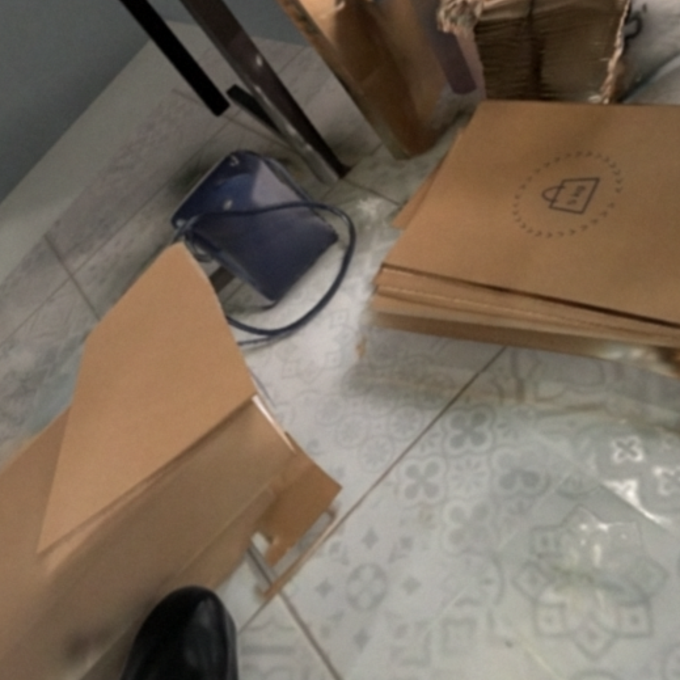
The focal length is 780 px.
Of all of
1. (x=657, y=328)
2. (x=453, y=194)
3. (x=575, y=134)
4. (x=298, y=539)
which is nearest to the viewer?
(x=657, y=328)

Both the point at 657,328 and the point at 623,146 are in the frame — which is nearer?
the point at 657,328

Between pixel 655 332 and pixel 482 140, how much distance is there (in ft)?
1.307

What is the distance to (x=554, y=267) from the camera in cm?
90.6

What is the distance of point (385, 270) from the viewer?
41.27 inches

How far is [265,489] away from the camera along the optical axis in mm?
979

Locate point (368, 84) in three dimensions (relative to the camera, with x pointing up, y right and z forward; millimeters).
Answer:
(417, 47, 1232)

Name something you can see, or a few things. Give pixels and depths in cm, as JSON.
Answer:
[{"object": "dark blue handbag", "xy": [274, 254], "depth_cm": 123.8}, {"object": "brown paper bag", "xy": [666, 181], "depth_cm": 89.1}]

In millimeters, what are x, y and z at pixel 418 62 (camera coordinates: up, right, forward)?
(482, 136, 1313)

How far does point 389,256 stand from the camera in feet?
3.455

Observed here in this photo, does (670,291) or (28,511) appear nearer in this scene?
(670,291)

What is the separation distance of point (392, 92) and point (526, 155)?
33.0cm

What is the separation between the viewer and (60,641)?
35.66 inches

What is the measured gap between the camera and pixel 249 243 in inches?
48.87

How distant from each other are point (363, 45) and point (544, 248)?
520 millimetres

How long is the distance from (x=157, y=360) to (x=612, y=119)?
2.150ft

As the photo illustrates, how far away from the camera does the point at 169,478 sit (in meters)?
0.907

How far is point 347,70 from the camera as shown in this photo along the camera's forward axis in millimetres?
1207
